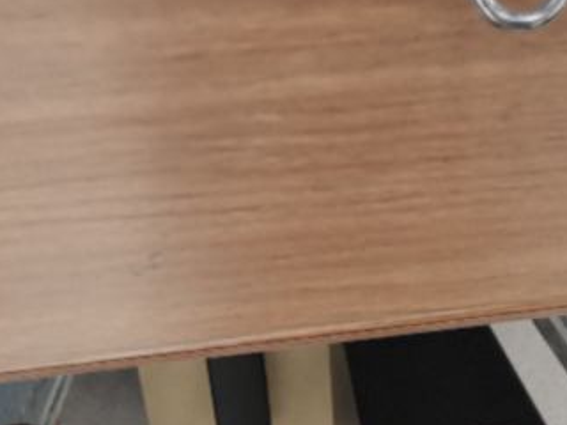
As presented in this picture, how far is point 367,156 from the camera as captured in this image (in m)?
0.131

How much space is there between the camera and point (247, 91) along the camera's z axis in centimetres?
12.4

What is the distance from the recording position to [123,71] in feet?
0.399

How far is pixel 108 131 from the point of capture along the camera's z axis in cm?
12.6

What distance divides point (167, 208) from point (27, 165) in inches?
1.07

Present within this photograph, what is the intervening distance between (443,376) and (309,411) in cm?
32.4

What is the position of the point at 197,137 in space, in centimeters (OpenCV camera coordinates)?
(-1.6, -1.4, 12.8)

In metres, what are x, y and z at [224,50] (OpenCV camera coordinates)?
(-0.011, -0.029, 0.121)

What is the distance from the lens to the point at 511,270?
14.5 cm

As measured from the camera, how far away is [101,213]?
0.133 m

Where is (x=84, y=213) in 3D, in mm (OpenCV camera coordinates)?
(-39, 0, 133)

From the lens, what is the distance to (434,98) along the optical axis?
0.417ft

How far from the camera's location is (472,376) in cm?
47.6

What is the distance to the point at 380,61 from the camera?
12.4 centimetres
